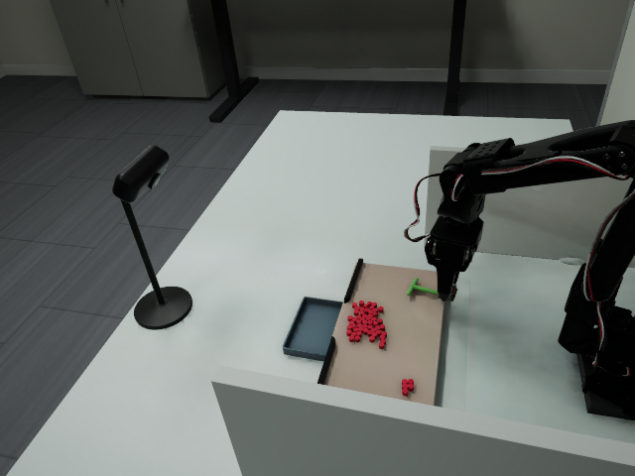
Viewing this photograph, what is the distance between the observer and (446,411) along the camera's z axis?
0.726 ft

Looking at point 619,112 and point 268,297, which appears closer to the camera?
point 268,297

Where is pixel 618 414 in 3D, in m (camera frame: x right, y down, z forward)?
(0.279, 0.163, 0.468)

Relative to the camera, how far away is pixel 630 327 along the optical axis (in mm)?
461

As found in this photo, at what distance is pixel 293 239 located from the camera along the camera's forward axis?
731 mm

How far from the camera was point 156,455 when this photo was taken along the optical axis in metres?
0.476

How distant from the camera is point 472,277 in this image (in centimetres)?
63.9

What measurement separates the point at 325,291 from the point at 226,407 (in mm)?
389

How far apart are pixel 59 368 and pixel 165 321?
1131 mm

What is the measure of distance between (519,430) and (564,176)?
0.844 ft

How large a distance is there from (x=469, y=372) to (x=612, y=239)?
201 millimetres

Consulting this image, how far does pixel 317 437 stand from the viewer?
249 mm

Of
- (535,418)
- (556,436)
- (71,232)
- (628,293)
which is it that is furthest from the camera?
(71,232)

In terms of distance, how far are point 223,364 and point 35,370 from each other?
125.0 centimetres

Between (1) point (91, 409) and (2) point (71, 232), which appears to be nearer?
(1) point (91, 409)

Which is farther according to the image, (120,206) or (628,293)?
(120,206)

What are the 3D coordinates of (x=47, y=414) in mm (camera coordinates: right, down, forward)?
(-747, 486, 1395)

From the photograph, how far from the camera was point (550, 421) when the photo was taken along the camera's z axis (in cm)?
47.3

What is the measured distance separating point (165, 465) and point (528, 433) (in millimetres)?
368

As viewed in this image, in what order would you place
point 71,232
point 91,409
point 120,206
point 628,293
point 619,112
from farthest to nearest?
1. point 120,206
2. point 71,232
3. point 619,112
4. point 628,293
5. point 91,409

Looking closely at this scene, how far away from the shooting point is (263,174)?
0.892m

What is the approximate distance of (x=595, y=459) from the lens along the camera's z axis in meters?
0.200

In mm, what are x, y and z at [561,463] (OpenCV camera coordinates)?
(100, 93, 208)
